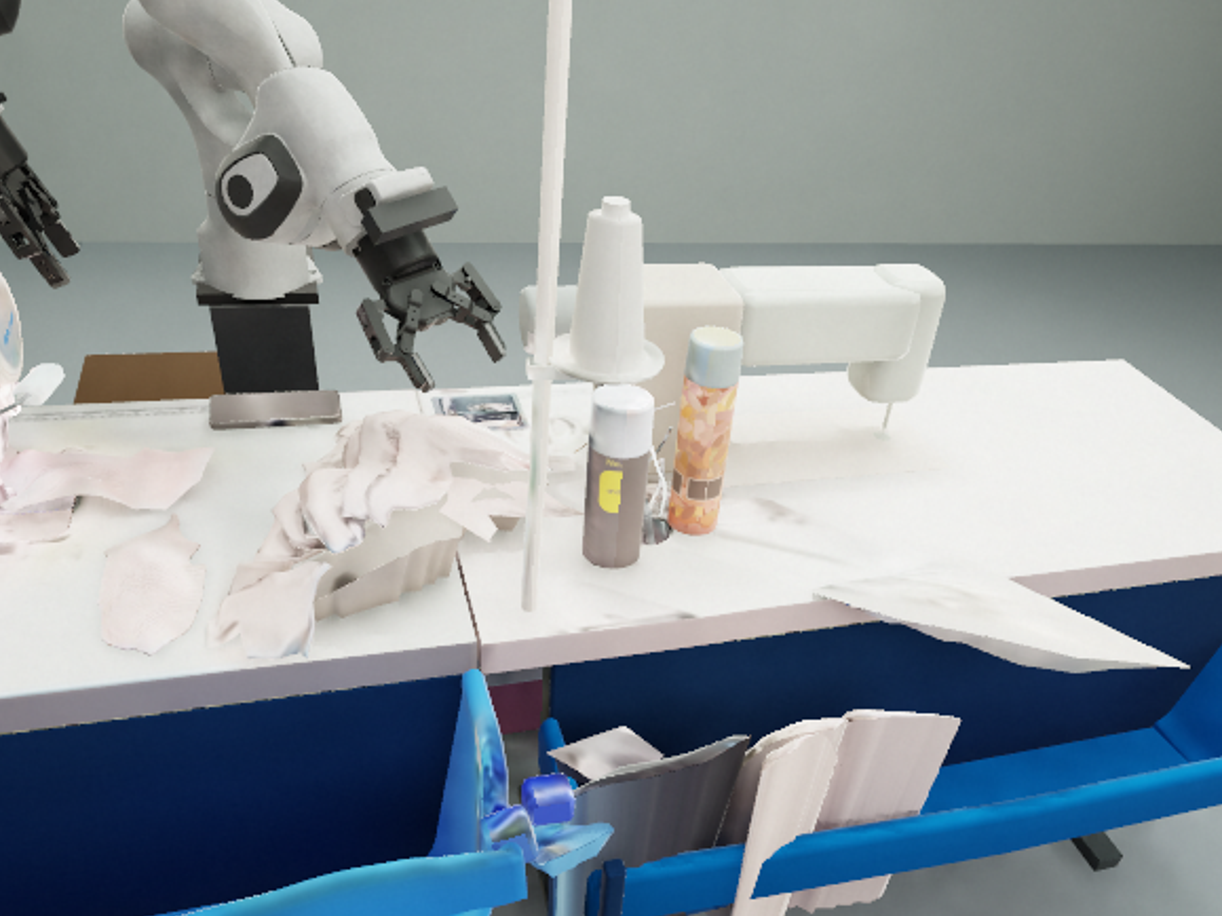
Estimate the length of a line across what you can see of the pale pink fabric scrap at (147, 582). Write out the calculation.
Actual size ≈ 9.7 cm
Endpoints: (103, 577), (202, 589)
Size in the image = √((202 − 103)² + (589 − 577)²) = 100 px
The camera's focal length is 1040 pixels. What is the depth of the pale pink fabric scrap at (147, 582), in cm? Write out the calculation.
Depth = focal length × actual size / size in the image = 1040 × 9.7 / 100 = 100.9 cm
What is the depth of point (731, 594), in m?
1.15
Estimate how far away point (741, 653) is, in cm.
116.8
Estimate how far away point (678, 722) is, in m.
1.21
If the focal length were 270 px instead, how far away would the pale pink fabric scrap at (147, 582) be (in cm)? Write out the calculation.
Depth = focal length × actual size / size in the image = 270 × 9.7 / 100 = 26.2 cm
